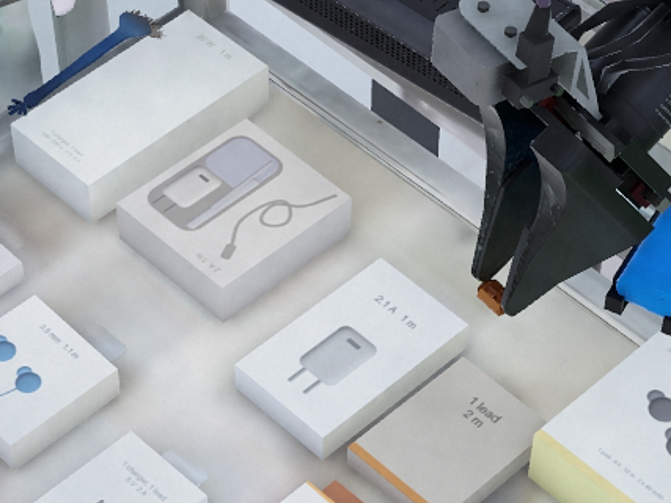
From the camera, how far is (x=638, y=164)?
0.97 metres

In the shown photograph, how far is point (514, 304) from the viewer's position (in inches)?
40.58

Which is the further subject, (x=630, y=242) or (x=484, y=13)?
(x=630, y=242)

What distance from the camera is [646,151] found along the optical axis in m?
0.97

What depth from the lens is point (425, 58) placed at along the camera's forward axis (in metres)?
1.17

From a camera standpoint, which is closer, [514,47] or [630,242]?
[514,47]

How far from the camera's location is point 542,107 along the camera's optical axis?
37.56 inches

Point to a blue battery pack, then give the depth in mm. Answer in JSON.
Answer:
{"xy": [646, 275], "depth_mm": 1070}

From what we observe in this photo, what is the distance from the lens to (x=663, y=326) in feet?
3.51

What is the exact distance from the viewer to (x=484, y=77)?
91.1 centimetres

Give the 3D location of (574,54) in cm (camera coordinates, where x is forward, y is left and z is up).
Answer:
(91.8, -10.4, 8.6)

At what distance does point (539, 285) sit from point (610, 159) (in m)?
0.10

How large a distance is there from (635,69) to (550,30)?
0.140ft

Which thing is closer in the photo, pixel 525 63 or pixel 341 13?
pixel 525 63

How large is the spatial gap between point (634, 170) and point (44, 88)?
1.232ft

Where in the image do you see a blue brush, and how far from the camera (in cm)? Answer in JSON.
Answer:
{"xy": [140, 29], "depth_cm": 121.9}

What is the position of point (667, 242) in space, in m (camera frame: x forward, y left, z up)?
(1.086, -0.172, 0.005)

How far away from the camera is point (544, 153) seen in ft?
3.10

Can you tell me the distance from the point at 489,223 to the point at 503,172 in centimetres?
3.2
